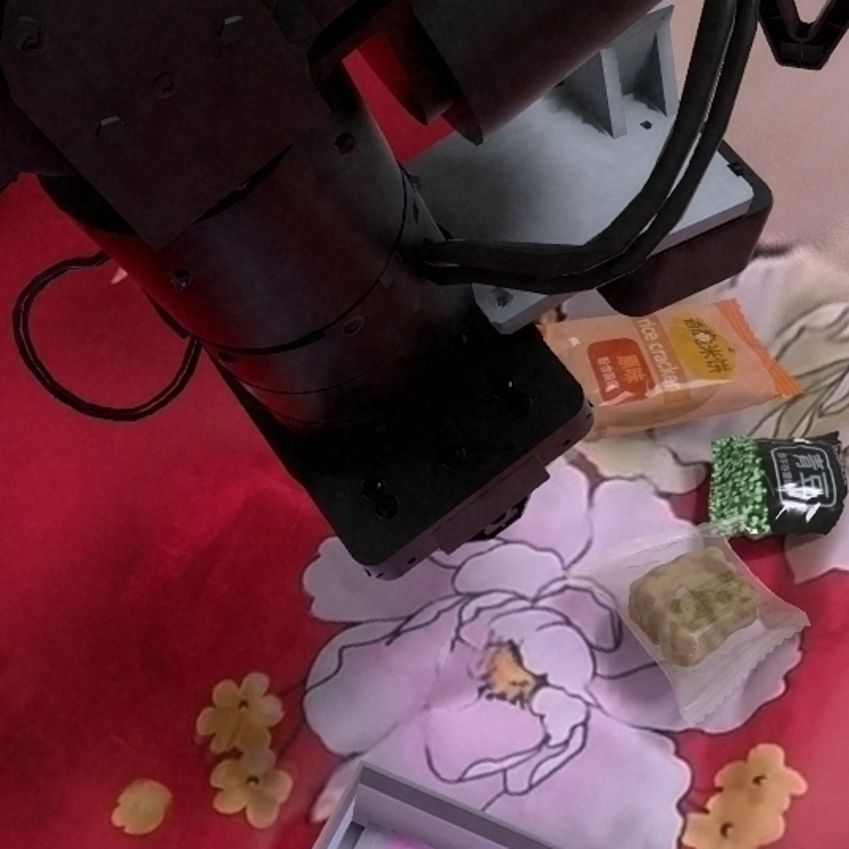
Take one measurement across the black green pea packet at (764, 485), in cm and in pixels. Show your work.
True span ~ 4.6 cm
Endpoints: (709, 488), (847, 482)
Span in the image = sqrt((847 - 709)**2 + (488 - 482)**2) = 138 px
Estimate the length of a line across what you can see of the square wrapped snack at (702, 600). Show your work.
True span ~ 5.7 cm
Endpoints: (648, 535), (756, 664)
Span in the image = sqrt((756 - 648)**2 + (664 - 535)**2) = 168 px
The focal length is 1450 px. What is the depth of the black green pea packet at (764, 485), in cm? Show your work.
Distance = focal length * true span / span in the image = 1450 * 4.6 / 138 = 48.3 cm
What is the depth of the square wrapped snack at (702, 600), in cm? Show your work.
Distance = focal length * true span / span in the image = 1450 * 5.7 / 168 = 49.2 cm
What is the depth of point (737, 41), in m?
0.257
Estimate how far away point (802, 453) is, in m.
0.508
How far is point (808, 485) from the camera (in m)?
0.499
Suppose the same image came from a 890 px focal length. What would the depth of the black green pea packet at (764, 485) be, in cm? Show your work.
Distance = focal length * true span / span in the image = 890 * 4.6 / 138 = 29.7 cm
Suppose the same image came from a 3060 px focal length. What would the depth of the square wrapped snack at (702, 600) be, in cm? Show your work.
Distance = focal length * true span / span in the image = 3060 * 5.7 / 168 = 103.8 cm
